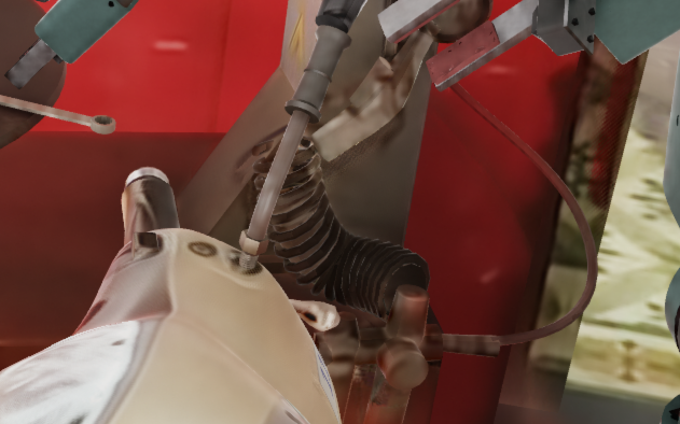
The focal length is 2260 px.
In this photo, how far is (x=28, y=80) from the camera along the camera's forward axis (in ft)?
6.290

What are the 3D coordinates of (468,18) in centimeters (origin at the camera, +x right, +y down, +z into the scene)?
(11.7, -17.6, 205.5)

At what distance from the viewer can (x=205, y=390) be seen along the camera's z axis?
1011 millimetres

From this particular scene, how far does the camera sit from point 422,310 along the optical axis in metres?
2.033

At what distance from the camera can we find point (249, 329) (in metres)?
1.138

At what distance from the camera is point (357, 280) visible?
2096mm

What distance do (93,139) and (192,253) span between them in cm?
120.8

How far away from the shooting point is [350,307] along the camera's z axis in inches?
83.92

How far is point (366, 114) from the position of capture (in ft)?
6.760

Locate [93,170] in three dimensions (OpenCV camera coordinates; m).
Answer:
(-0.251, -0.042, 2.300)

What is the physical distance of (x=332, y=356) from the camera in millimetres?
2039

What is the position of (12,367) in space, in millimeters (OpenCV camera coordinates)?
(-155, 74, 1071)

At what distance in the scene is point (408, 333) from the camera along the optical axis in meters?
2.039
